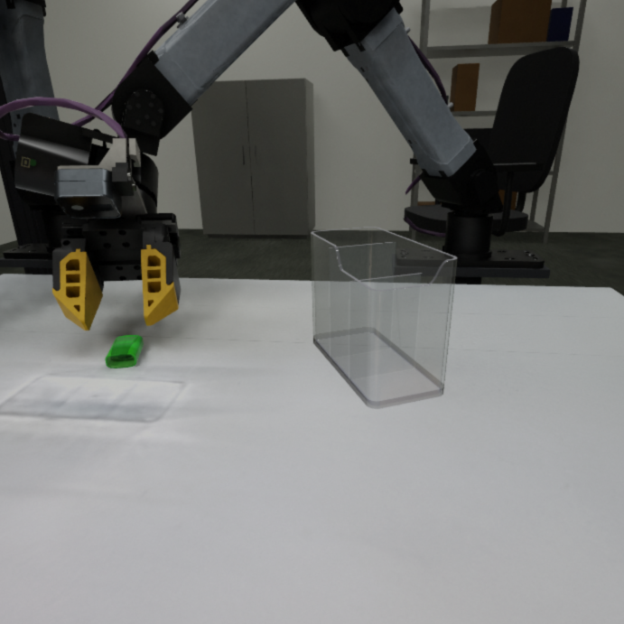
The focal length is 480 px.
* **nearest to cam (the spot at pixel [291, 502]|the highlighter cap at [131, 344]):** The spot at pixel [291, 502].
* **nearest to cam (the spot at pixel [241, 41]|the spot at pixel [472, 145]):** The spot at pixel [241, 41].
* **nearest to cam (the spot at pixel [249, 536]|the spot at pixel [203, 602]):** The spot at pixel [203, 602].
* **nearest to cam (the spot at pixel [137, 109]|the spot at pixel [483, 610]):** The spot at pixel [483, 610].
